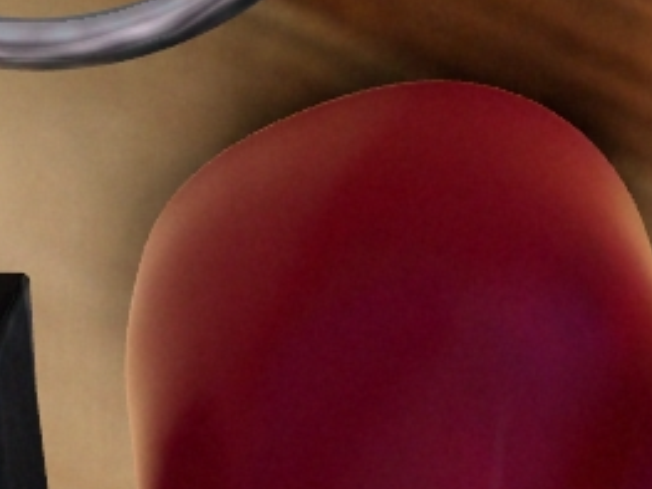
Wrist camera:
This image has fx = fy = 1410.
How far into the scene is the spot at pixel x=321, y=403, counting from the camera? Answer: 8.3 cm
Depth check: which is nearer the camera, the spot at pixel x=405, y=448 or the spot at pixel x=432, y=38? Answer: the spot at pixel x=405, y=448
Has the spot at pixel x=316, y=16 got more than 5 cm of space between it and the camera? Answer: yes
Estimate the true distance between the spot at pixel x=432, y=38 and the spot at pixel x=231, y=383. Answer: 3.3 cm
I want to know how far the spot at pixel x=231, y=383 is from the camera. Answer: 8.7 cm
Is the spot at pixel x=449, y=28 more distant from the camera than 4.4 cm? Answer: yes
